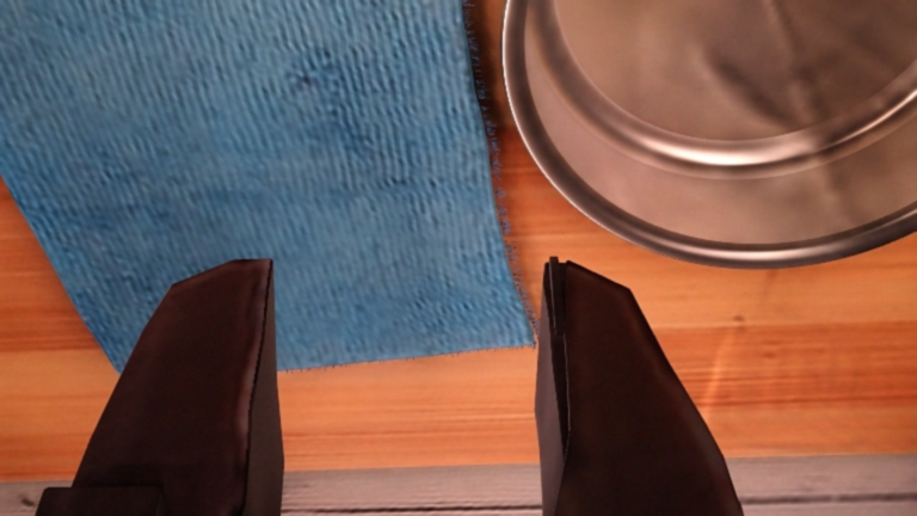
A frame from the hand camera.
How much do the fingers need to go left or right to get in line with pixel [519, 416] (cm)? Use a full sentence.
The left/right gap between the gripper fingers and pixel [519, 416] measures 2.3 centimeters to the right.

can u tell if pixel [216, 131] is left or right of gripper
Use a full sentence.
Compared with the jaws, pixel [216, 131] is off to the left.

Does the extended centerline of the gripper come within 3 centimeters of pixel [43, 16]?
No.

How far forward until the jaws are level with pixel [519, 416] (cm)? Use a full sentence.
The gripper's remaining advance to be level with pixel [519, 416] is 9.5 centimeters.

What is the depth gap between the gripper fingertips and pixel [43, 16], along the approach direction only (cm)? Use a full sentence.
Counting only the direction the gripper points, pixel [43, 16] is ahead of the jaw tips by 9.0 centimeters.

Would the gripper still be short of pixel [216, 131] after advancing 5 centimeters in the direction it points?
Yes.

